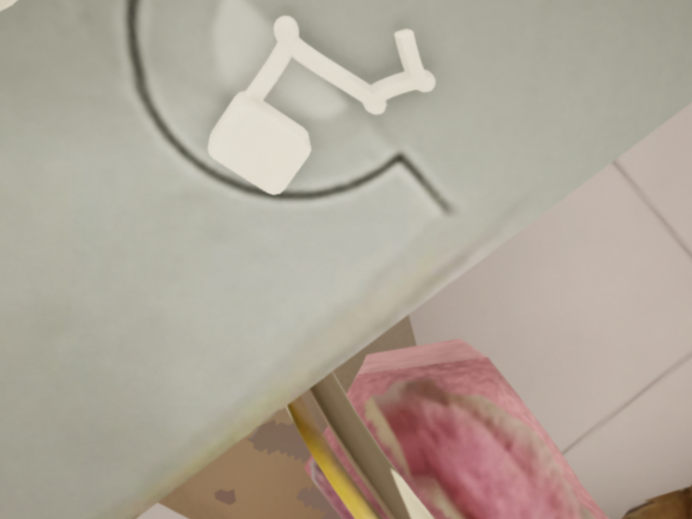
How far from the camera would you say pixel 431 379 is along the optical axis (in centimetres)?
62.0

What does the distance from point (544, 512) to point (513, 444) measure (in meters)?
0.054

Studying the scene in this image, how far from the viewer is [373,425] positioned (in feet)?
1.928

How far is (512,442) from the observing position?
0.569m

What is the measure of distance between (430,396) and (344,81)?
46.5 cm

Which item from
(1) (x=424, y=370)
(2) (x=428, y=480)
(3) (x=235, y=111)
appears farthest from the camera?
(1) (x=424, y=370)

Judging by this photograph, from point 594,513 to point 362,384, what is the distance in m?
0.191

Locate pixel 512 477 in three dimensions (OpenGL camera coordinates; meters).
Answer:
(0.111, -0.146, -0.544)

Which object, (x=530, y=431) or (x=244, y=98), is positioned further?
(x=530, y=431)

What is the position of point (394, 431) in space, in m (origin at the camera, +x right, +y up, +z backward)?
(0.034, -0.122, -0.577)

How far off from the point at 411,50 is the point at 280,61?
0.026m

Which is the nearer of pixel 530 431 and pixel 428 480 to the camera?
pixel 428 480

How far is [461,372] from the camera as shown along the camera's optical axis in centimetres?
62.4

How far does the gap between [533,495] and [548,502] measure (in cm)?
1.1

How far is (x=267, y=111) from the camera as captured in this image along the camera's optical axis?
0.162 metres

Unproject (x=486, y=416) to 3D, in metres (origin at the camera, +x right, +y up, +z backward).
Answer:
(0.100, -0.112, -0.579)

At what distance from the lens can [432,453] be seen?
556mm

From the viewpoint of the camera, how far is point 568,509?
0.538 m

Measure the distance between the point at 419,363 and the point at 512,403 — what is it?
0.291 ft

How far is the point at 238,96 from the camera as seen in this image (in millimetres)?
164

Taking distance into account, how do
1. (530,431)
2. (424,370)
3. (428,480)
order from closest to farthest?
1. (428,480)
2. (530,431)
3. (424,370)

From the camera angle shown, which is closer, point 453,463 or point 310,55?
point 310,55

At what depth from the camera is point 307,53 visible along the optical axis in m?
0.159
